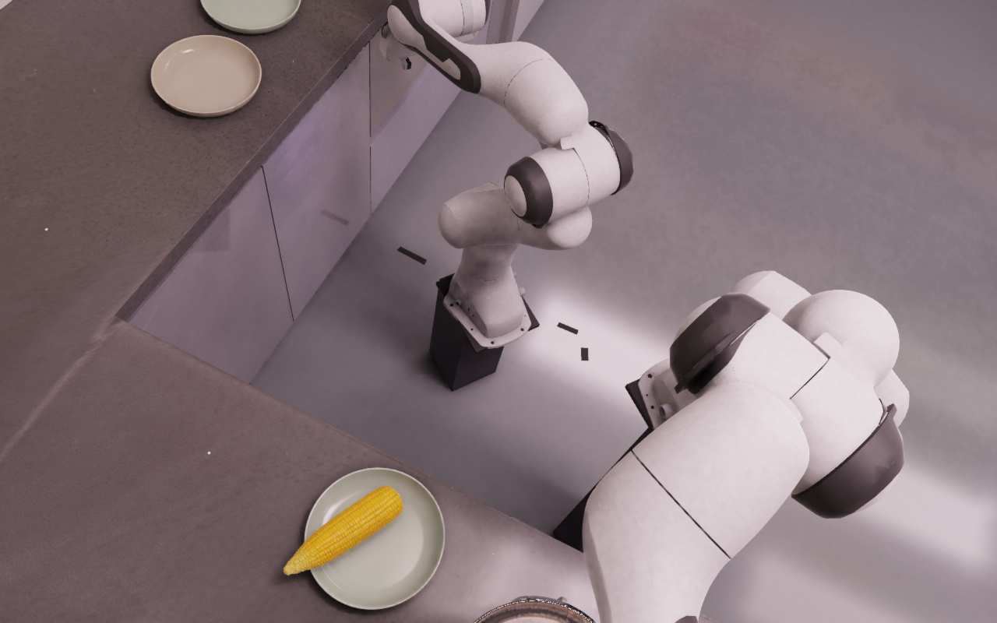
Please report the distance between the lens and the cream plate located at x=212, y=68. Tell me briefly. -> 1.49 m from the camera.
the cream plate located at x=212, y=68, width
Tell me briefly. -> Looks like 0.20 m.
